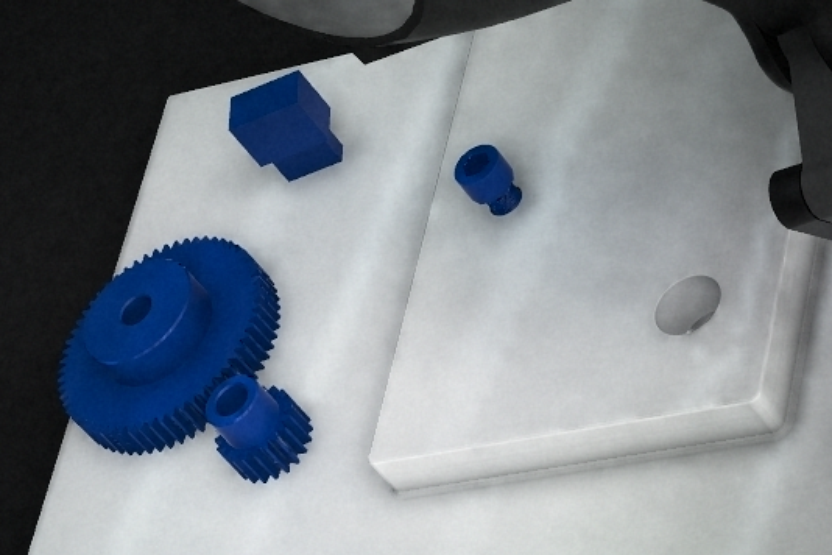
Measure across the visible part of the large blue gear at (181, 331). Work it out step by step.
Physical size: about 6.2 cm
Endpoints: (82, 428), (255, 260)
Size in the image = sqrt((255 - 82)^2 + (428 - 260)^2) = 241 px
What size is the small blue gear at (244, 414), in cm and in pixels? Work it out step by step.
Physical size: about 2.6 cm
Endpoints: (218, 385), (289, 462)
Size in the image = sqrt((289 - 218)^2 + (462 - 385)^2) = 105 px
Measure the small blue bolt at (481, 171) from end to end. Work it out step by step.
Physical size: about 1.8 cm
Endpoints: (465, 151), (512, 210)
Size in the image = sqrt((512 - 465)^2 + (210 - 151)^2) = 75 px
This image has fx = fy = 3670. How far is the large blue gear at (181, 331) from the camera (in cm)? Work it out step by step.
Distance from the camera = focal length * physical size / size in the image = 3670 * 6.2 / 241 = 94.4 cm
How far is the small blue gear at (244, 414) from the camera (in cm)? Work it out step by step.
Distance from the camera = focal length * physical size / size in the image = 3670 * 2.6 / 105 = 90.9 cm
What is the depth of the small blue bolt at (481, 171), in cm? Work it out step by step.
Distance from the camera = focal length * physical size / size in the image = 3670 * 1.8 / 75 = 88.1 cm
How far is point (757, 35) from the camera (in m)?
0.707
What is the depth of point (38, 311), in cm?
100.8
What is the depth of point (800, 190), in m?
0.705
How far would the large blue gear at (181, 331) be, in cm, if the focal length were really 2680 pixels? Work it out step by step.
Distance from the camera = focal length * physical size / size in the image = 2680 * 6.2 / 241 = 68.9 cm
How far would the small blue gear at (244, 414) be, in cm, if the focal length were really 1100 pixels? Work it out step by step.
Distance from the camera = focal length * physical size / size in the image = 1100 * 2.6 / 105 = 27.2 cm
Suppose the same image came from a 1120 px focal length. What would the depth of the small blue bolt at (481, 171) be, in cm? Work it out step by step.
Distance from the camera = focal length * physical size / size in the image = 1120 * 1.8 / 75 = 26.9 cm
